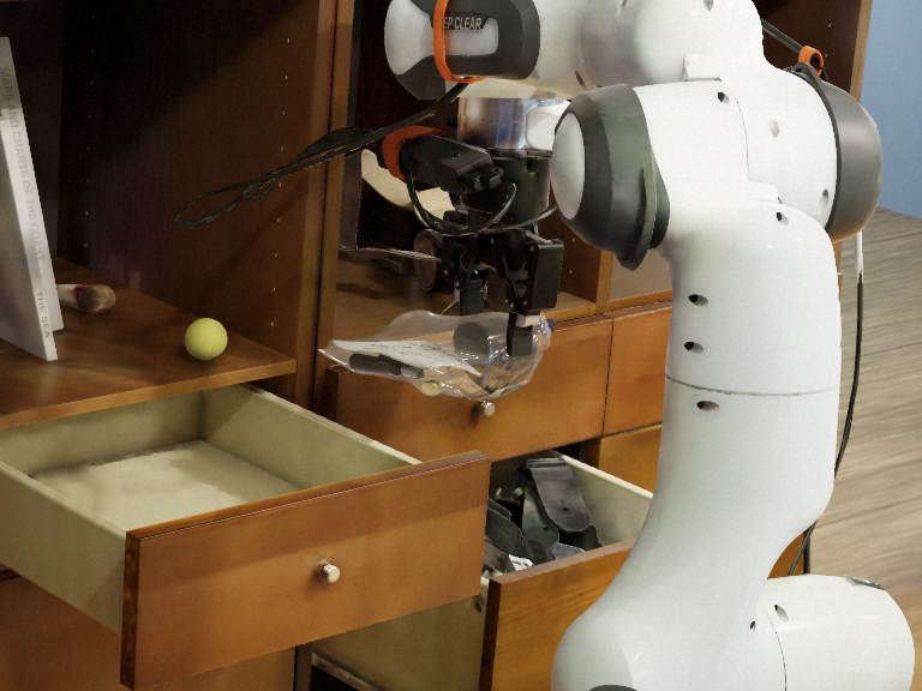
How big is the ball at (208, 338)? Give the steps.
Physical size ≈ 3.6 cm
Opposite edges: (184, 338), (226, 338)
Size in the image = 226 − 184 = 42 px
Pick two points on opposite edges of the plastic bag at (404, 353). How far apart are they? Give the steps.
Physical size ≈ 18.9 cm
Opposite edges: (320, 352), (542, 356)
Size in the image = √((542 − 320)² + (356 − 352)²) = 222 px
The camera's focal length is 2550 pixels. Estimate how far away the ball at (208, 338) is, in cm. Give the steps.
Depth = focal length × physical size ÷ size in the image = 2550 × 3.6 ÷ 42 = 218.6 cm
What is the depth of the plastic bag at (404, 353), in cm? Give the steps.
Depth = focal length × physical size ÷ size in the image = 2550 × 18.9 ÷ 222 = 217.1 cm
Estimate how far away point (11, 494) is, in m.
2.017
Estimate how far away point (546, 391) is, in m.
2.456
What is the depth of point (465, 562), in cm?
209.6
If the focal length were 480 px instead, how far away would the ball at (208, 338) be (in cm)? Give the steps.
Depth = focal length × physical size ÷ size in the image = 480 × 3.6 ÷ 42 = 41.1 cm
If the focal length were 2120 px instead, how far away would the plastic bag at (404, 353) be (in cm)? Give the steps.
Depth = focal length × physical size ÷ size in the image = 2120 × 18.9 ÷ 222 = 180.5 cm
